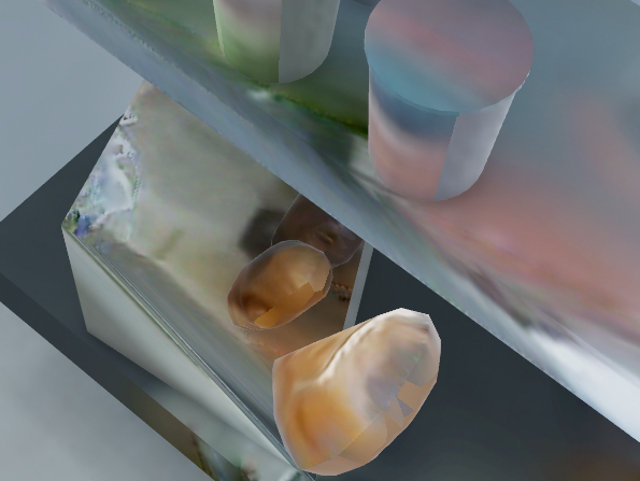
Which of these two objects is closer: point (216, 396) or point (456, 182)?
point (456, 182)

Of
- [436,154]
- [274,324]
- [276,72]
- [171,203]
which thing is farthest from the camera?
[171,203]

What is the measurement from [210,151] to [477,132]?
529mm

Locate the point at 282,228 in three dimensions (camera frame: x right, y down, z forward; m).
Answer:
(-0.034, -0.011, 1.222)

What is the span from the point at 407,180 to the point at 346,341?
25.0 cm

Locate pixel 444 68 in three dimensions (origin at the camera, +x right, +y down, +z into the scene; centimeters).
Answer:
(7.2, -9.9, 77.3)

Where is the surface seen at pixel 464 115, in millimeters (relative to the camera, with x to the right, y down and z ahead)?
(82, -71, 769)

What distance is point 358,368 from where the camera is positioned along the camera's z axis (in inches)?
40.85

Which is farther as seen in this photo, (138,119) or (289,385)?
(138,119)

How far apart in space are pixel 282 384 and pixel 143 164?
0.287m

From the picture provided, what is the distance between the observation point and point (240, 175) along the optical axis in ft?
4.176

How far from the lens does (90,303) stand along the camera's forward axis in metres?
1.360

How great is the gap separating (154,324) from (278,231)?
164mm

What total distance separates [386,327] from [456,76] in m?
0.327

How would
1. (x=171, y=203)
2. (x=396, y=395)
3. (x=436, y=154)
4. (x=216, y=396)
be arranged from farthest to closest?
(x=216, y=396), (x=171, y=203), (x=396, y=395), (x=436, y=154)

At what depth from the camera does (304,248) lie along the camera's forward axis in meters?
1.122

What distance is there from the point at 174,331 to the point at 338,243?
18.9cm

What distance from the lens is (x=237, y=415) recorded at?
1.354m

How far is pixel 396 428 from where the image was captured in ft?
3.416

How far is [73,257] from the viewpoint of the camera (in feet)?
4.217

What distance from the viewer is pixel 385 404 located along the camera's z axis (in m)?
1.027

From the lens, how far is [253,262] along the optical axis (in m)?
1.162

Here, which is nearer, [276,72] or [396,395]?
[276,72]
